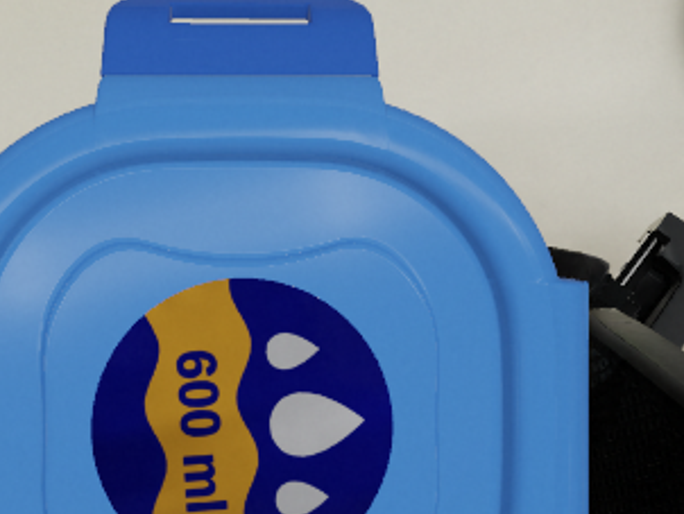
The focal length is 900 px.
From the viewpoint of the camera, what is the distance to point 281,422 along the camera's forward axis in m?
0.109

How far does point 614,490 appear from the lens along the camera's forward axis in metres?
0.112

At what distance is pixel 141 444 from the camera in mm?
107

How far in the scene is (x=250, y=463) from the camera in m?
0.108

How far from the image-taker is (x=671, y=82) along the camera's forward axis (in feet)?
0.971

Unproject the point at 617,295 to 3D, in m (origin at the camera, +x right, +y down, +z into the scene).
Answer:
(0.062, 0.009, 0.210)

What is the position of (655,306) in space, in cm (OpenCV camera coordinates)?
(7.1, 1.1, 21.3)

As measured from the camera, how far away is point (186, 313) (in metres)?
0.107

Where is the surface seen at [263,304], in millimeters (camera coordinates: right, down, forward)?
(-10, 6, 108)

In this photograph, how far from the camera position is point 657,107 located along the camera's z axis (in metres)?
0.296

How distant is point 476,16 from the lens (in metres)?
0.287

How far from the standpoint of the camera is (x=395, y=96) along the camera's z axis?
0.932ft
